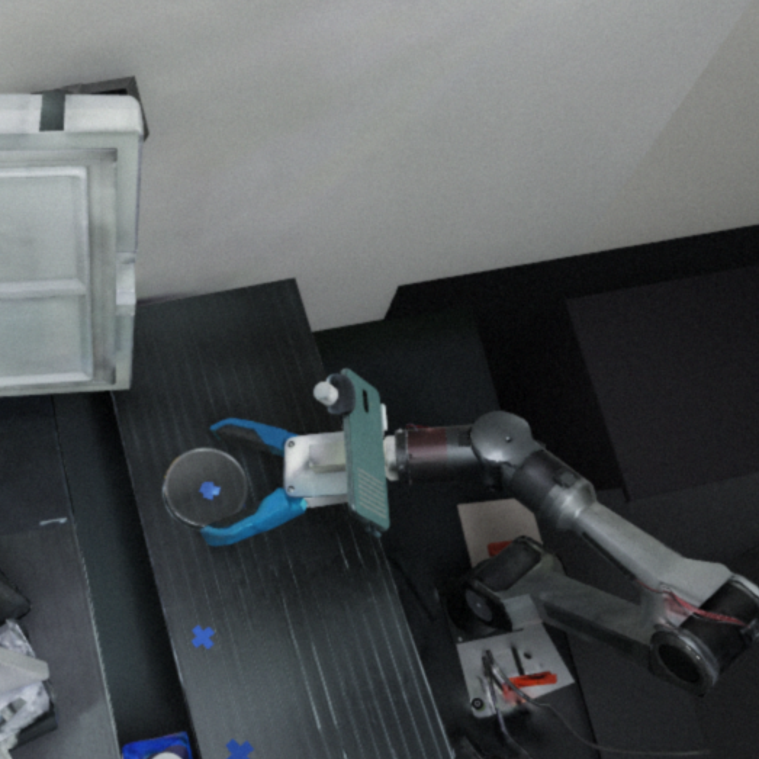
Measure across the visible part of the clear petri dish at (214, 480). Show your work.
Actual size ≈ 9.5 cm
Opposite edges: (165, 504), (242, 467)
Size in the image = √((242 - 165)² + (504 - 467)²) = 85 px
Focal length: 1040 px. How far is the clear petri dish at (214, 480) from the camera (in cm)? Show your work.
Distance from the camera = focal length · actual size / size in the image = 1040 · 9.5 / 85 = 116.2 cm
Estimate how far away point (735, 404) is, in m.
1.502
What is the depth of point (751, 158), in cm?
132.4
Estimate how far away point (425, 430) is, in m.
1.048
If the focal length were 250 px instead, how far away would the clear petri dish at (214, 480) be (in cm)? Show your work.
Distance from the camera = focal length · actual size / size in the image = 250 · 9.5 / 85 = 27.9 cm
